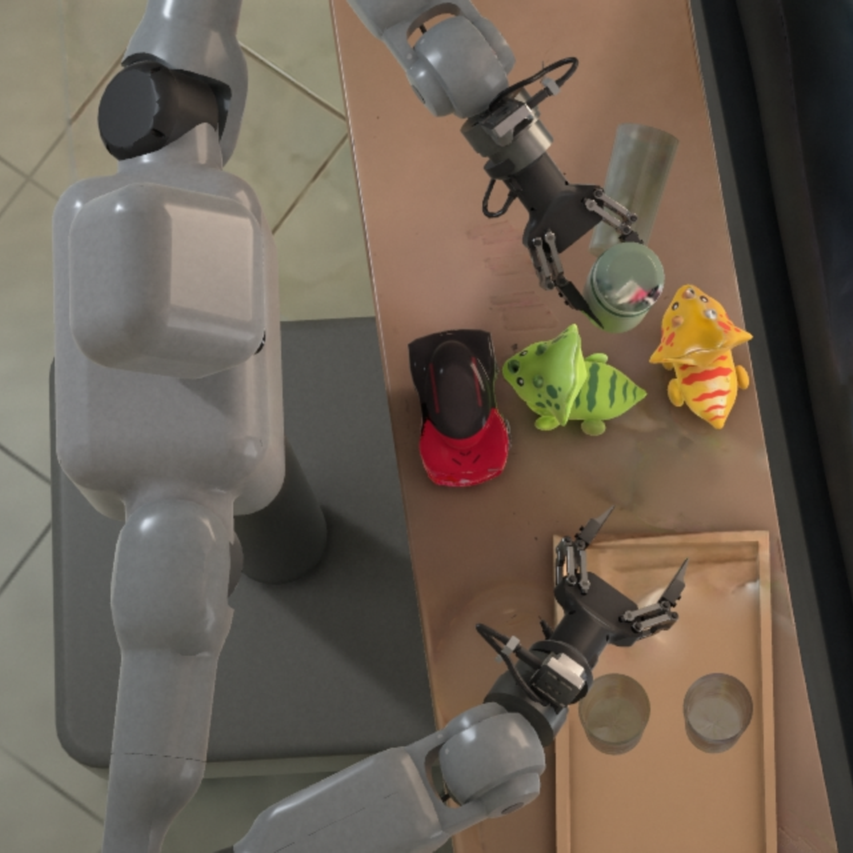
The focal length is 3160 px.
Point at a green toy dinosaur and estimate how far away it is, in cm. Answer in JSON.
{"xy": [549, 377], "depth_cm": 325.0}
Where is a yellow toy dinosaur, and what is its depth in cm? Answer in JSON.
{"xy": [685, 319], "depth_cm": 326.9}
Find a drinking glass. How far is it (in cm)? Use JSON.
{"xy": [716, 697], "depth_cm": 327.6}
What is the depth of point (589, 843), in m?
3.26
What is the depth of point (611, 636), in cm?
299.6
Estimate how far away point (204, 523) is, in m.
2.90
